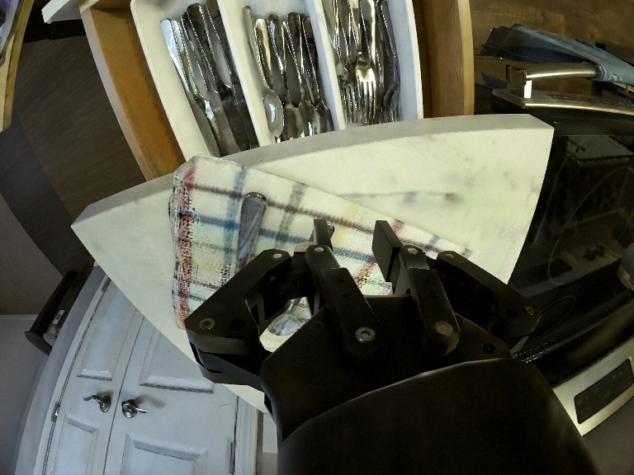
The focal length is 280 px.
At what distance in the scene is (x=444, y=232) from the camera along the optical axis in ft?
0.785

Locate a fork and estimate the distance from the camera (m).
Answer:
(365, 77), 0.270 m

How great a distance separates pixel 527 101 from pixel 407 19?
152mm

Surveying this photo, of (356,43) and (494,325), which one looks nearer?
(494,325)

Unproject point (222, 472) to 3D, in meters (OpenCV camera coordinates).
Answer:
(-0.248, 0.616, 0.509)

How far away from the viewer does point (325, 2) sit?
22.7 cm

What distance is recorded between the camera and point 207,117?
0.313m

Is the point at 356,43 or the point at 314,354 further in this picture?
the point at 356,43

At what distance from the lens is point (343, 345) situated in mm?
74

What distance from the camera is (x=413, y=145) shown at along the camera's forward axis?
185 mm

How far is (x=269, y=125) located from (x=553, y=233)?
0.380m

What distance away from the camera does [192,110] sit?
0.999 feet

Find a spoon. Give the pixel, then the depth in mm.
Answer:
[307,130], 321 mm

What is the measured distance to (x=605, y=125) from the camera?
15.8cm

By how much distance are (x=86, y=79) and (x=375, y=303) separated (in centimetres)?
144.6

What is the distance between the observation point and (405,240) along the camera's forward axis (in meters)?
0.239

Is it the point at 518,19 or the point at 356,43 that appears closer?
the point at 356,43

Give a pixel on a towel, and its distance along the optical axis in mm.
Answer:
(559, 50), 229 mm

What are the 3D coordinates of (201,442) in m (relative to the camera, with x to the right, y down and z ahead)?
(-0.323, 0.572, 0.573)

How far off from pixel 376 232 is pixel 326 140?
0.272ft
